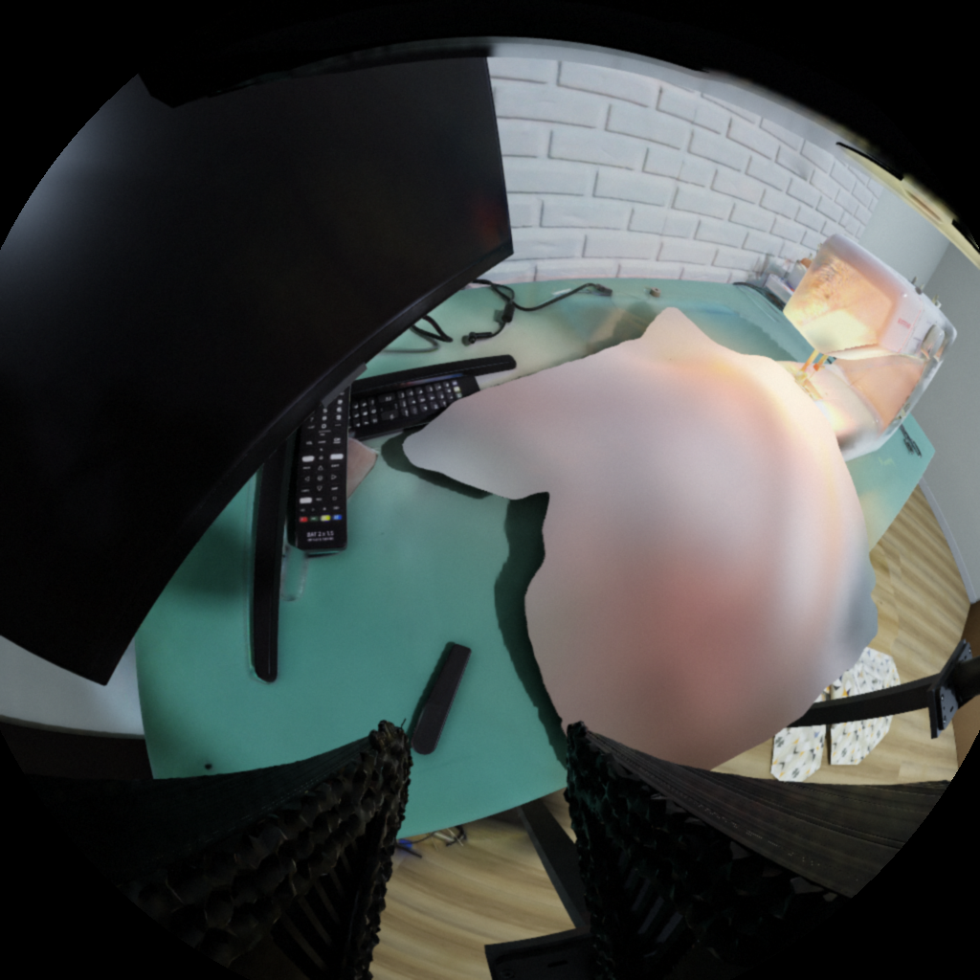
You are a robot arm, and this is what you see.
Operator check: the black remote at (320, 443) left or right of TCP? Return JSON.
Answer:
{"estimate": "left"}
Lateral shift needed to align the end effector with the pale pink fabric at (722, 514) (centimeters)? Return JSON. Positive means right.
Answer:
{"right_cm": 20.1}
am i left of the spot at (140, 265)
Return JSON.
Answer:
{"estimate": false}
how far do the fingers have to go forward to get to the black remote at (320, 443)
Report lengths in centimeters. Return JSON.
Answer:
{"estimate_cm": 23.7}
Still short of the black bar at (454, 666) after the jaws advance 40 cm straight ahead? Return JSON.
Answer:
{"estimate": false}
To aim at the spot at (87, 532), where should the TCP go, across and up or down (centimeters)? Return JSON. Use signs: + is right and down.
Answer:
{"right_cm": -20.8, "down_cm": -3.9}
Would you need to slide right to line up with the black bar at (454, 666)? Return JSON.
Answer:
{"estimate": false}
